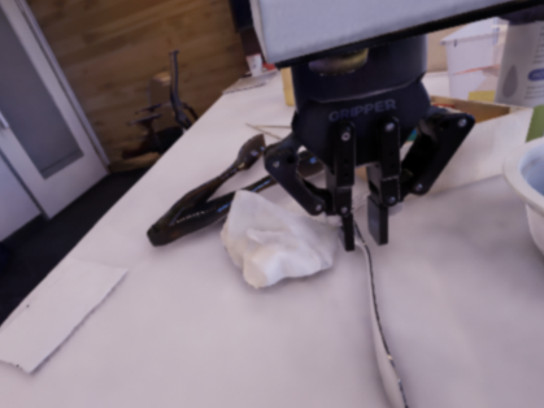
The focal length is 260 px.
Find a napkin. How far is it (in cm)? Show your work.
Pixel: (261, 246)
Opposite edges: (220, 233), (333, 254)
Span in pixels = sqrt((333 - 220)^2 + (254 - 233)^2) = 115 px
True span ≈ 10.6 cm
Distance from the camera = focal length * true span / span in pixels = 260 * 10.6 / 115 = 24.0 cm
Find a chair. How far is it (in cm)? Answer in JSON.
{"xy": [152, 139], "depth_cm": 186.8}
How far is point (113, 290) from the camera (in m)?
0.26
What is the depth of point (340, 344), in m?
0.17
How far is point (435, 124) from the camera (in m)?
0.16
